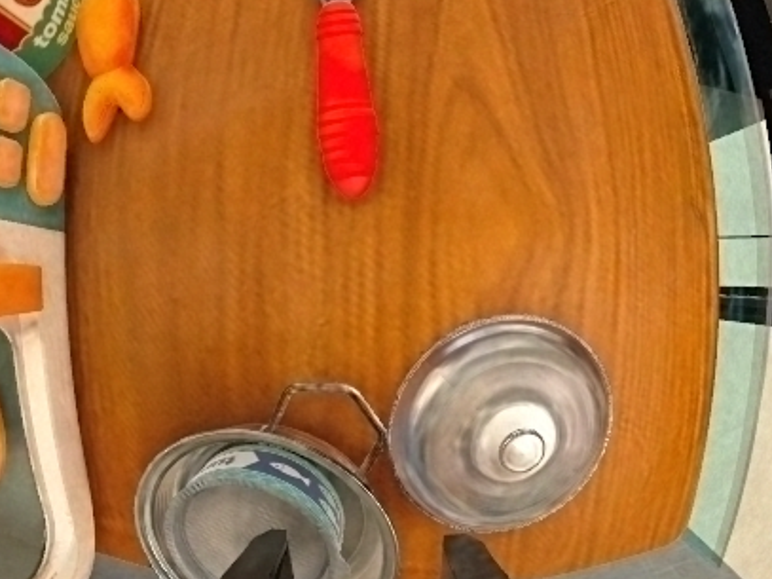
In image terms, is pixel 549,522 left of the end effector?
no
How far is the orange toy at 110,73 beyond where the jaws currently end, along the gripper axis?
That'd be 24 mm.
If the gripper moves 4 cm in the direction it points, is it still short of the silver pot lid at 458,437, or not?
no
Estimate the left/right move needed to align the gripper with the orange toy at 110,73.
Maybe 111 mm left.
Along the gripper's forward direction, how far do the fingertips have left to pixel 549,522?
Approximately 34 mm.
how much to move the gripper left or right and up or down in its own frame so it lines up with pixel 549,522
Aligning the claw with pixel 549,522 in the gripper frame takes 79 mm right and 12 mm down.
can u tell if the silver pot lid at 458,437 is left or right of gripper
The answer is right.
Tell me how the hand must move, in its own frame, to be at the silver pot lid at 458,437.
Go 33 mm right, 39 mm up and 22 mm forward.
